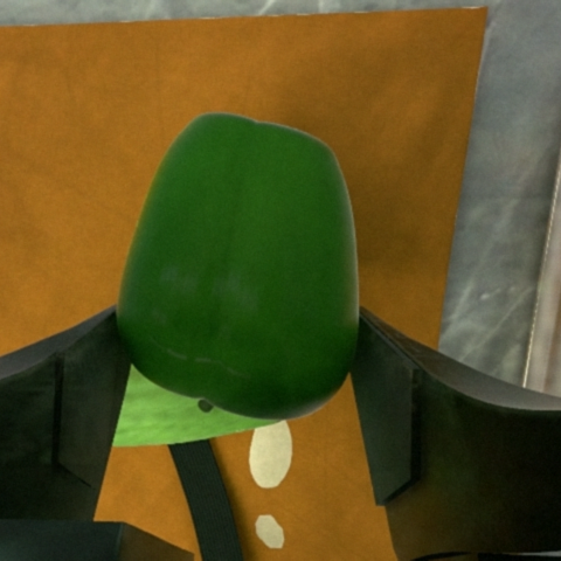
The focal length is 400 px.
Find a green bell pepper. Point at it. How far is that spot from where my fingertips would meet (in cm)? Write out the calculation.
Where the fingertips would meet: at (240, 300), depth ≈ 14.7 cm
Green bell pepper: at (264, 243), depth ≈ 10.4 cm
Forward = object depth − fingertip depth = 10.4 − 14.7 = -4.3 cm
Right of the fingertips ≈ 0.7 cm
Down from the fingertips ≈ -1.7 cm
Total distance = √(forward² + right² + down²) = √((-4.3)² + 0.7² + (-1.7)²) = 4.7 cm
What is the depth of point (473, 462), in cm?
6.9
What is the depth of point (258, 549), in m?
0.262
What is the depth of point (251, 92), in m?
0.208
